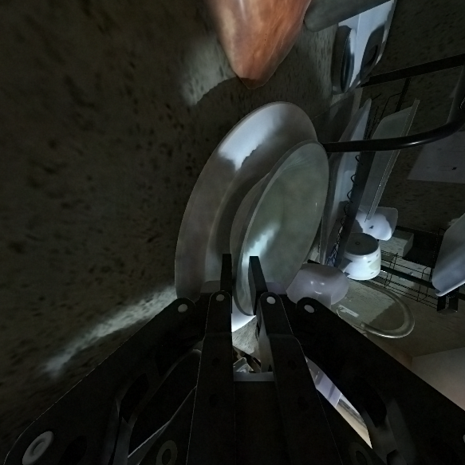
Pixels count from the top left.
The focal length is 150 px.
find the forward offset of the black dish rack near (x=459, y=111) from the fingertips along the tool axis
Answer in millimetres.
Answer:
about 102 mm
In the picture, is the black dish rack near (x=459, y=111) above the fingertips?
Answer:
yes
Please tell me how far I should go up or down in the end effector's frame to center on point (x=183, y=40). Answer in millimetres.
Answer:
up by 144 mm
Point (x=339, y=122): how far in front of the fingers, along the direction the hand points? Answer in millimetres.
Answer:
about 264 mm
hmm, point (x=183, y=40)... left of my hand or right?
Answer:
left
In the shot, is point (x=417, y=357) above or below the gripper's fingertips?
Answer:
below
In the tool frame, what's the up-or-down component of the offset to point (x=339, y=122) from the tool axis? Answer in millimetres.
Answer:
up by 147 mm
